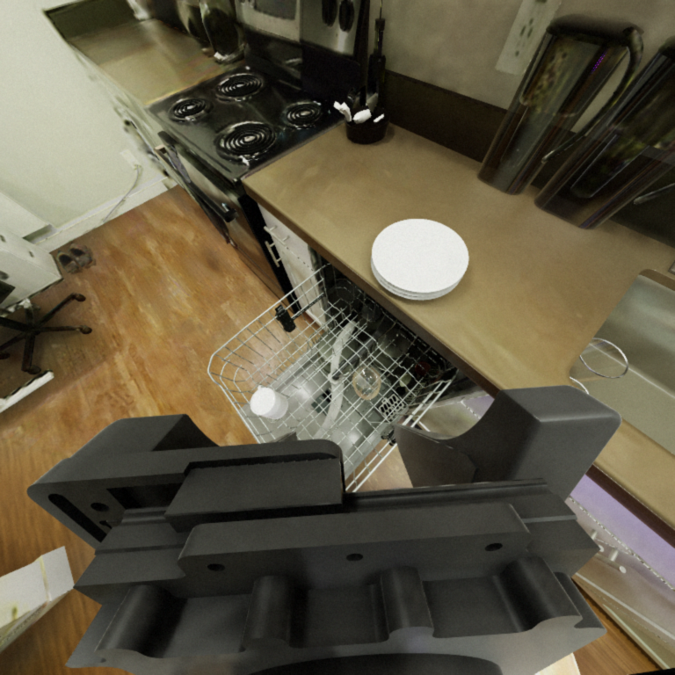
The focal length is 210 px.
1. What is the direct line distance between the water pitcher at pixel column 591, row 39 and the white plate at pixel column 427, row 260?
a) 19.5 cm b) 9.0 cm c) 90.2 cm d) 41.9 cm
d) 41.9 cm
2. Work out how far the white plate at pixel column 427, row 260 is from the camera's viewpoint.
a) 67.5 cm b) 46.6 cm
b) 46.6 cm
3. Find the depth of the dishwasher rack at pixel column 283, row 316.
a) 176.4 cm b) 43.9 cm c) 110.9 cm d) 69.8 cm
d) 69.8 cm
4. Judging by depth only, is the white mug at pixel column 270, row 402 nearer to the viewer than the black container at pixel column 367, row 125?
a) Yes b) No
a) Yes
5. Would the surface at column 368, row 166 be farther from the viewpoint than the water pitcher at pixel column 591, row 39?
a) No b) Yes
b) Yes
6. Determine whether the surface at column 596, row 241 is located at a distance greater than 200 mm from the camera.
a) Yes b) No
a) Yes
